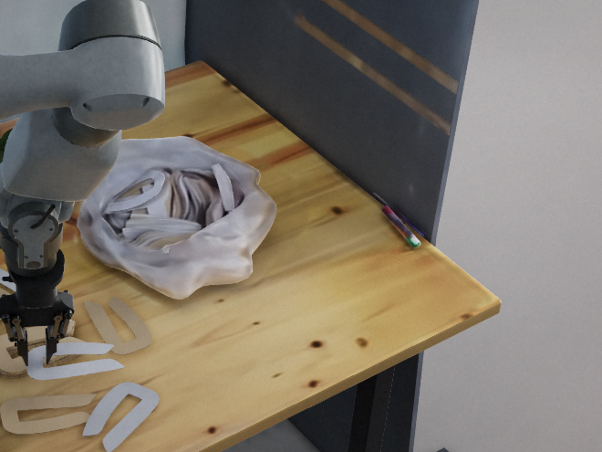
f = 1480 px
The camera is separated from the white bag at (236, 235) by 2.12 m.
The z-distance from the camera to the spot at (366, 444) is 2.35 m.
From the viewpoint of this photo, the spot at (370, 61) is 2.25 m away.
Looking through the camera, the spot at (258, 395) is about 1.97 m away.
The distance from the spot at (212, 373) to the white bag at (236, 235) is 0.22 m.
